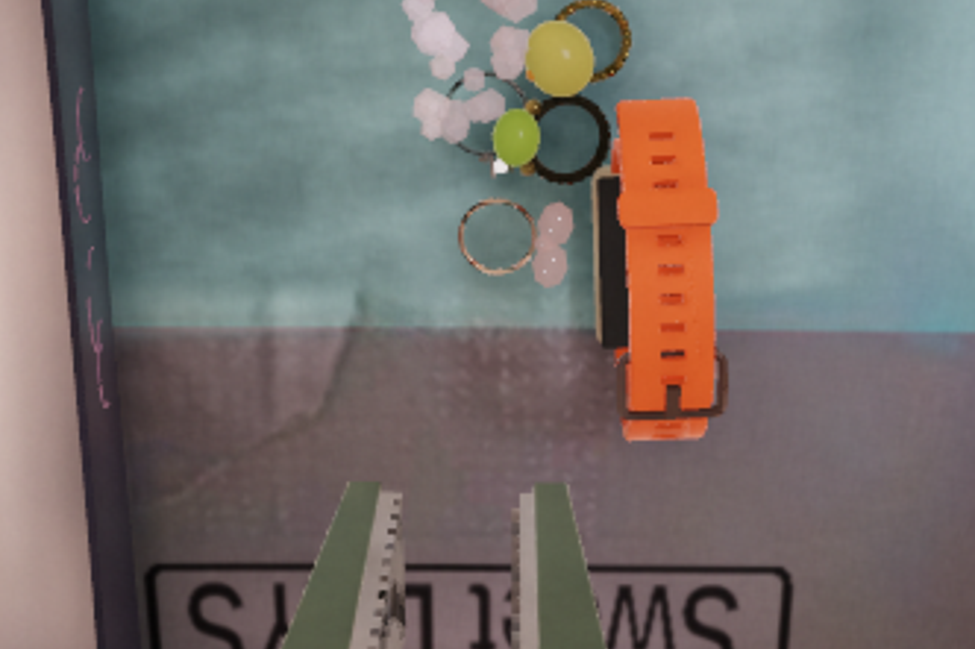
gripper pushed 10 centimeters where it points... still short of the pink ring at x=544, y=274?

yep

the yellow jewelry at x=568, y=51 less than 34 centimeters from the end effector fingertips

yep

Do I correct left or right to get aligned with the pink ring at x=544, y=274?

right

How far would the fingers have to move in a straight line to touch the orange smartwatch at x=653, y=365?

9.5 centimeters

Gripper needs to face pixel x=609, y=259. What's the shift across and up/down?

3.0 centimeters to the right, then 0.3 centimeters up

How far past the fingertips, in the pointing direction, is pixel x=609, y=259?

13.8 centimeters

